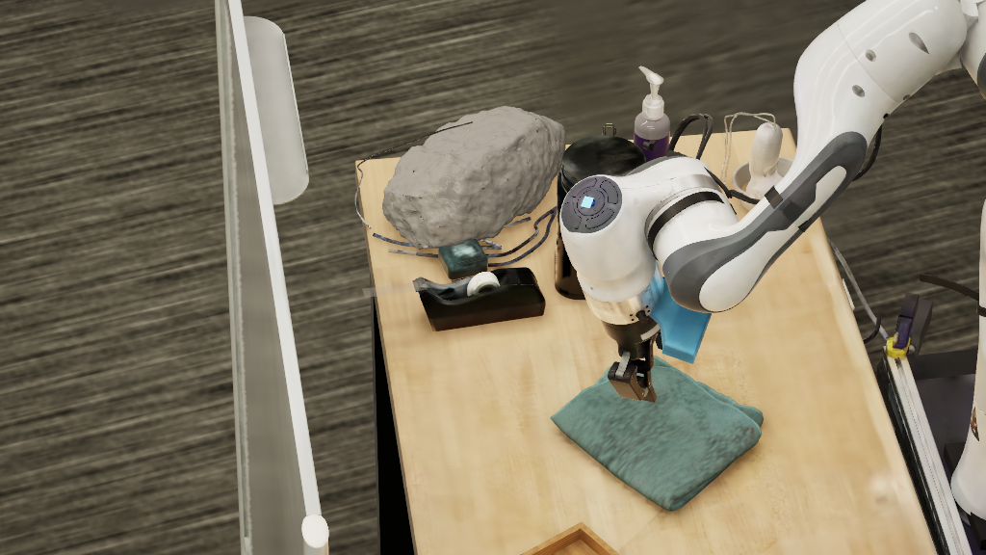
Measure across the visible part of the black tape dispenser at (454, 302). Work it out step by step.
Real size ≈ 5.9 cm
Endpoints: (452, 282), (458, 328)
Apparent size = sqrt((458 - 452)^2 + (328 - 282)^2) = 46 px
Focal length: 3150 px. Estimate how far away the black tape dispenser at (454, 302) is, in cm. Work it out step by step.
Distance from the camera = focal length * real size / apparent size = 3150 * 5.9 / 46 = 404.0 cm
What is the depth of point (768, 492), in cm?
370.1
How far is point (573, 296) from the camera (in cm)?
397.6
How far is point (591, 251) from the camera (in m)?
3.33
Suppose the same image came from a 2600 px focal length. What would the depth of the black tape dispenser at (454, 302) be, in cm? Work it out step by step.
Distance from the camera = focal length * real size / apparent size = 2600 * 5.9 / 46 = 333.5 cm
